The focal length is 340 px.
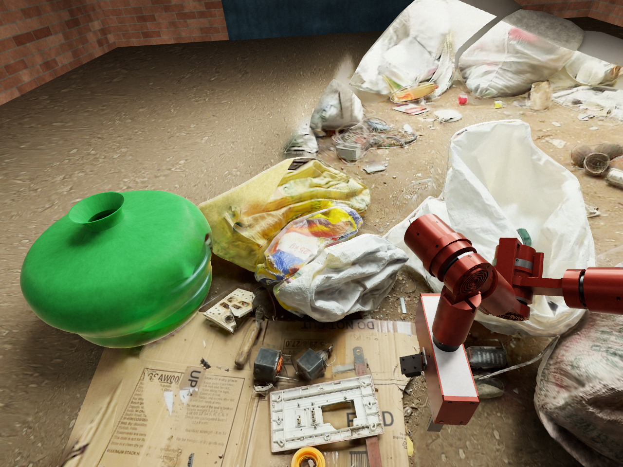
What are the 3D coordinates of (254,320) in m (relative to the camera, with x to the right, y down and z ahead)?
(-0.157, 0.241, 0.929)

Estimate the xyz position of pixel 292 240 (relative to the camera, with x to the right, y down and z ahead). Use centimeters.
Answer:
(-5.3, 2.0, 94.7)

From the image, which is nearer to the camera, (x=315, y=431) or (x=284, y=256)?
(x=315, y=431)

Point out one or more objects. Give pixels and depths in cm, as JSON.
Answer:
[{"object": "white sack", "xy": [363, 259], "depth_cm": 88.2}, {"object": "off-white block", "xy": [229, 318], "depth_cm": 92.5}, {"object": "white plastic plate", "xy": [296, 422], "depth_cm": 74.0}, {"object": "brown tool handle", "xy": [239, 357], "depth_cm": 84.7}, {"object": "dark grey block", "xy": [307, 368], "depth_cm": 78.9}, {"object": "green plastic container", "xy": [124, 299], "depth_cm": 75.2}]

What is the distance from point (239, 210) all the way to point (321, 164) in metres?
0.45

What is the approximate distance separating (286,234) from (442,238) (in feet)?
2.04

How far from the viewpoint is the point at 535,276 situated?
0.55 m

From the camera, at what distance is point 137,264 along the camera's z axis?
0.78 m

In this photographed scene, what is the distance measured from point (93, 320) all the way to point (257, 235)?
1.501 feet

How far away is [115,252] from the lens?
799mm

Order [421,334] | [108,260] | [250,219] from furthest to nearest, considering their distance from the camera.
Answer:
[250,219] → [108,260] → [421,334]

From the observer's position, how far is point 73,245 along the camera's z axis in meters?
0.82

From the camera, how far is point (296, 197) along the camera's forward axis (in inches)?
46.42

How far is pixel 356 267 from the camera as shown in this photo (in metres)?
0.87

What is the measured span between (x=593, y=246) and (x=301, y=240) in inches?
27.47

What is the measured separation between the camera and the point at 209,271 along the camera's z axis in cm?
101.3

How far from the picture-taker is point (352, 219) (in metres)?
1.11

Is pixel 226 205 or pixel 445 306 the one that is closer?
pixel 445 306
